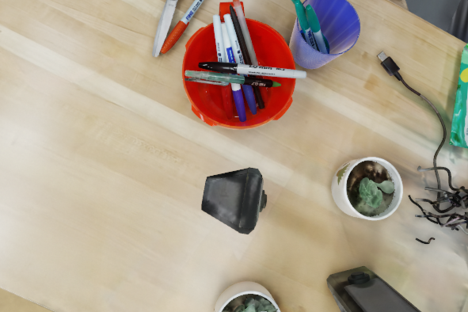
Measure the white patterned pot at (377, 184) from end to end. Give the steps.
Physical span ≈ 9.5 cm
Edge pixels: (331, 188), (403, 188)
Apparent span = 403 − 331 = 72 px
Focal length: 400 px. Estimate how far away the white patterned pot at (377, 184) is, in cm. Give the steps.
Depth = focal length × physical span / apparent span = 400 × 9.5 / 72 = 52.8 cm
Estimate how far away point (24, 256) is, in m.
0.48
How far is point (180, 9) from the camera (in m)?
0.56
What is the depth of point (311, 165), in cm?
55.8
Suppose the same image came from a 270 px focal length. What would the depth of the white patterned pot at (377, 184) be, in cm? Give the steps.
Depth = focal length × physical span / apparent span = 270 × 9.5 / 72 = 35.6 cm
